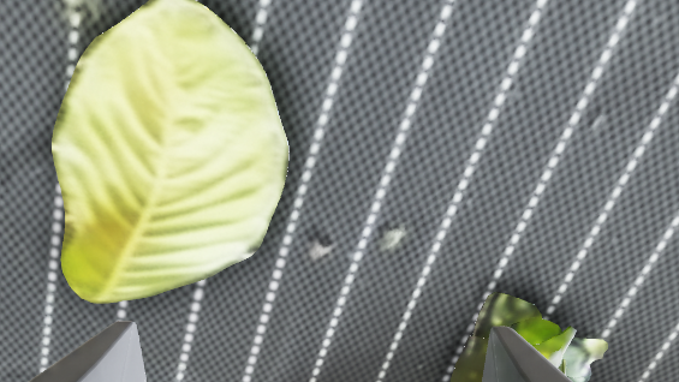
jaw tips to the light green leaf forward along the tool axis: 7.5 centimeters
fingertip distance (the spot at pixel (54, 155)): 10.3 centimeters
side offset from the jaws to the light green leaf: left 4.5 centimeters
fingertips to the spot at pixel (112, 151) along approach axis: 7.6 centimeters
